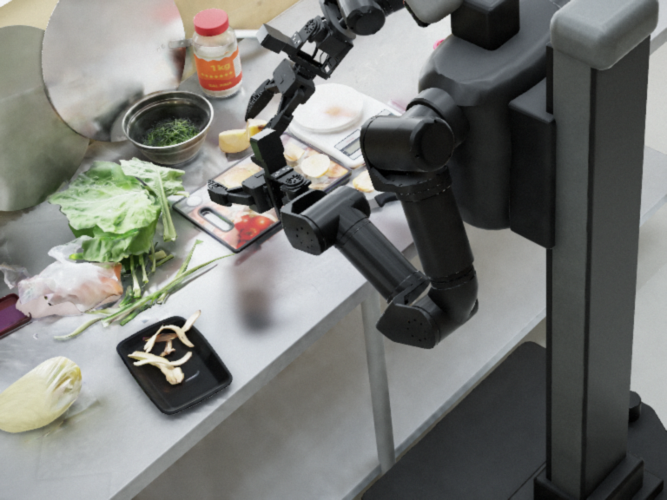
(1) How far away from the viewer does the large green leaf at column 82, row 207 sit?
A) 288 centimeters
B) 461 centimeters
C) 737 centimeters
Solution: A
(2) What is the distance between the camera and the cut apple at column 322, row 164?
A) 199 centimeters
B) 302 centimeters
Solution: B
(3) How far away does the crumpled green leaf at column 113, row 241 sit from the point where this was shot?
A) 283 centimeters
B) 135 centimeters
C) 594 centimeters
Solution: A
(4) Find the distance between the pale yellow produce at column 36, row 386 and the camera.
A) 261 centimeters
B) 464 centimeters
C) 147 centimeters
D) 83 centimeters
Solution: A
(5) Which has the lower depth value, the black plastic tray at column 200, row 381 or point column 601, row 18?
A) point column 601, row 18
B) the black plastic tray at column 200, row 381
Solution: A
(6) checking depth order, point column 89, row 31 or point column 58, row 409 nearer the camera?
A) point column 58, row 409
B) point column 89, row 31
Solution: A
